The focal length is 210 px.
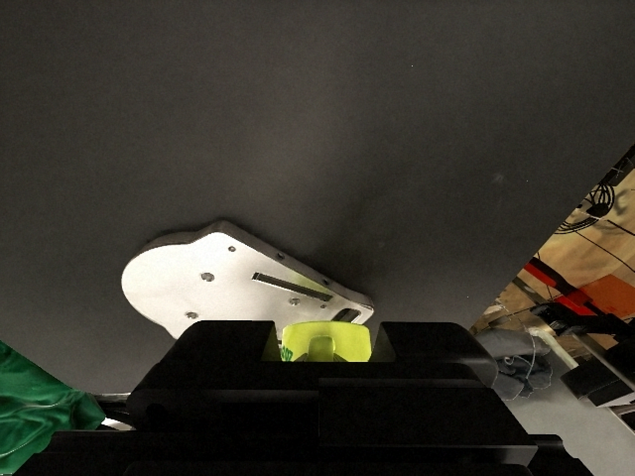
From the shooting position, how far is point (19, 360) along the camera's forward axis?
0.317 metres

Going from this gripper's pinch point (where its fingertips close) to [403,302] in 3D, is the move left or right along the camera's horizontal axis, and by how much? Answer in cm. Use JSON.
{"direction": "right", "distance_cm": 12.7}

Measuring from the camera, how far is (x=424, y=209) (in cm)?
21.5

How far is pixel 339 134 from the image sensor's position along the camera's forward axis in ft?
0.543

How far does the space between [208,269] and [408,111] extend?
0.743ft

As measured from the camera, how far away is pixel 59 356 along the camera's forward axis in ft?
0.971

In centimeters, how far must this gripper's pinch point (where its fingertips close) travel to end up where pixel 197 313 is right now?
17.3

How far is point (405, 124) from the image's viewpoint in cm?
16.6

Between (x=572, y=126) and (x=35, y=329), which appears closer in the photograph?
(x=572, y=126)

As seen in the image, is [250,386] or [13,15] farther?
[13,15]

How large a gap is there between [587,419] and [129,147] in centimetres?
196.0

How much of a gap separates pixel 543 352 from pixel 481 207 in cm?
150.4

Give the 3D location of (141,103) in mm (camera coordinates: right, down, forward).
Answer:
(-122, -93, 142)

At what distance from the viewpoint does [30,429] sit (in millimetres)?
331

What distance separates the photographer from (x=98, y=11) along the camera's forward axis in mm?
116

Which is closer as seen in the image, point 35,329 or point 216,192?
point 216,192

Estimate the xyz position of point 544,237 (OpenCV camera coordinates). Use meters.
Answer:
(0.284, -0.001, 0.257)

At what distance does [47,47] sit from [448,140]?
281 millimetres

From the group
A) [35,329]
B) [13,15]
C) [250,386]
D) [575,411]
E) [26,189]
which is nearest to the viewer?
[250,386]

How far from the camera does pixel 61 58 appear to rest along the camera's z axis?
12.5 cm

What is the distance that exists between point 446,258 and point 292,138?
234mm

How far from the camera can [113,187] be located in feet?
0.562

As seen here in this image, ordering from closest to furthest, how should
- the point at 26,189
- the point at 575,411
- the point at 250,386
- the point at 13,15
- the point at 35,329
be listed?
the point at 250,386 → the point at 13,15 → the point at 26,189 → the point at 35,329 → the point at 575,411

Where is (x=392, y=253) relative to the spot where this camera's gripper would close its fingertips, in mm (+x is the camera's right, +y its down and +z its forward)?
(89, -66, 103)

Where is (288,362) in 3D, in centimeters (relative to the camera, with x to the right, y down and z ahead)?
(-0.5, 2.2, 3.7)

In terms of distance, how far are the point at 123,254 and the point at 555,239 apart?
211.0 centimetres

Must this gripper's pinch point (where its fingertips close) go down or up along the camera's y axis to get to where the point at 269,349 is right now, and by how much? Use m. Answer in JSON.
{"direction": "up", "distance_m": 0.060}
